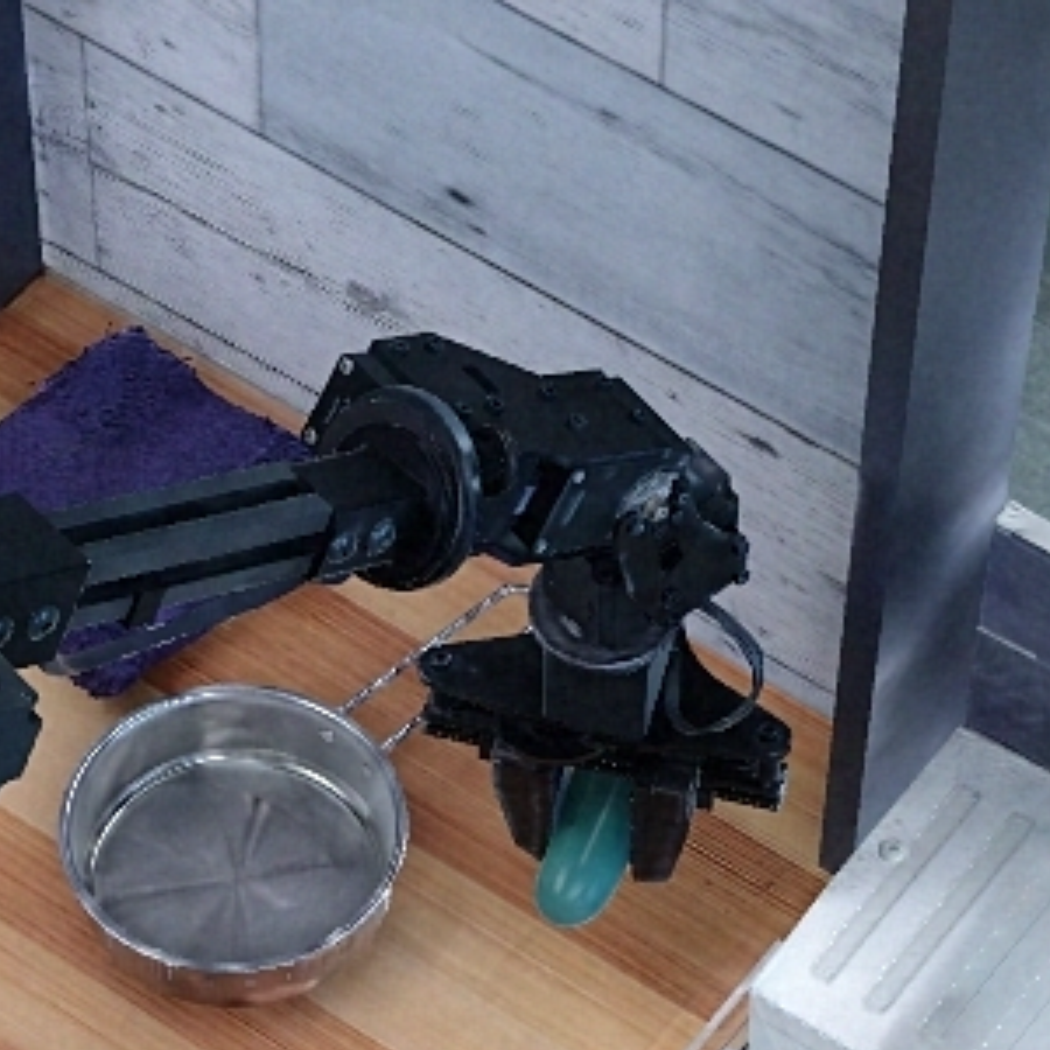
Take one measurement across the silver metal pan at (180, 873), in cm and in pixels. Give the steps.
Physical size ≈ 8.1 cm
Edge pixels: (283, 690), (367, 947)
Size in pixels = sqrt((367 - 283)^2 + (947 - 690)^2) = 270 px
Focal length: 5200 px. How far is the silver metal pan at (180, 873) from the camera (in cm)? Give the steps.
Depth = focal length * physical size / size in pixels = 5200 * 8.1 / 270 = 156.0 cm
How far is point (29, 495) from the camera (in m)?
1.566
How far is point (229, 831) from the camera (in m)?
1.506
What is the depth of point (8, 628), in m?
1.152
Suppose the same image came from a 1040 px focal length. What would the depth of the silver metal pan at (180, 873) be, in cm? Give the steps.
Depth = focal length * physical size / size in pixels = 1040 * 8.1 / 270 = 31.2 cm
